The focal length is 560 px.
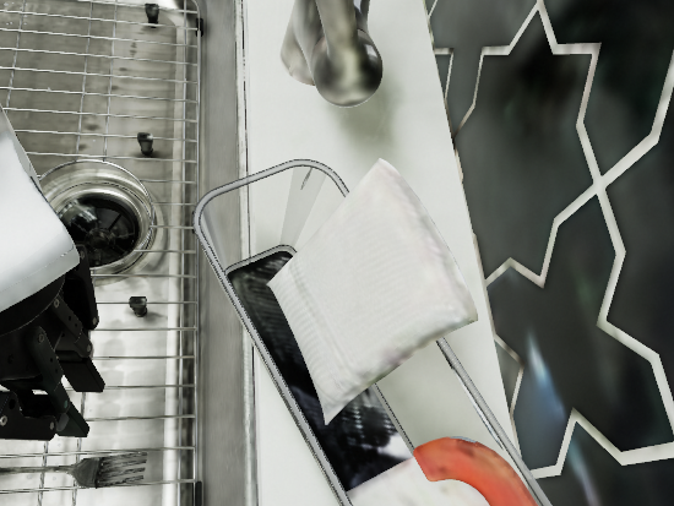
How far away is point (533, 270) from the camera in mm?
289

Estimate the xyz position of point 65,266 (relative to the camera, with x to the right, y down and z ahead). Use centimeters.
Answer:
(-10.5, 0.5, 21.0)

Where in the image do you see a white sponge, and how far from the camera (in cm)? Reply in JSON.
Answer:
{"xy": [369, 277], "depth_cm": 23.0}

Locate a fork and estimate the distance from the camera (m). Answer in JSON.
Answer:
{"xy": [82, 469], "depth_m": 0.433}

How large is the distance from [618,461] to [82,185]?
552 mm

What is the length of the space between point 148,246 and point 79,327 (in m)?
0.24

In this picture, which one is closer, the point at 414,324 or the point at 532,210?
the point at 414,324

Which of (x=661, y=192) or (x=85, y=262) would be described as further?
(x=85, y=262)

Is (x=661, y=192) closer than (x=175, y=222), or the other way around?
(x=661, y=192)

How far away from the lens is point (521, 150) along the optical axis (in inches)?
11.97

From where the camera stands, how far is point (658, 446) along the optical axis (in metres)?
0.21

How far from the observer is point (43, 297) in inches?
10.60

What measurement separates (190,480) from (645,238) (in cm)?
38.0

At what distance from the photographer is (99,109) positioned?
0.63 meters

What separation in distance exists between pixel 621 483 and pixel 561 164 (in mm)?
139

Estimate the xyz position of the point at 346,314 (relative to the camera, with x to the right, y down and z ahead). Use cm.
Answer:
(0.4, 2.7, 24.1)

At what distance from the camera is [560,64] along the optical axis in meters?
0.28

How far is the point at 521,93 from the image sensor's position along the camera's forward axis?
1.005ft

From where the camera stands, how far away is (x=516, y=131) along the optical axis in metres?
0.31
